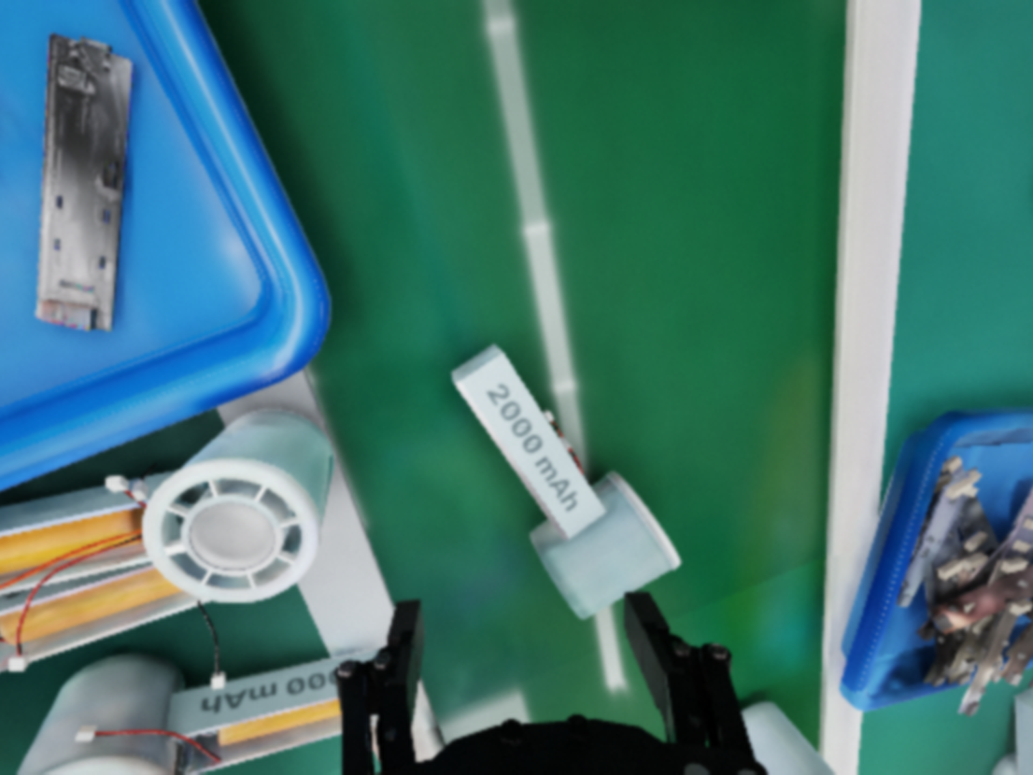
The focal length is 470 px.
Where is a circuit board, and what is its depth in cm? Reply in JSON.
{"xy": [102, 110], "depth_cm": 15.7}
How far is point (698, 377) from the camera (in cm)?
27.7
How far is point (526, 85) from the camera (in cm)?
20.8
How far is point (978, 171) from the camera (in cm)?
27.7
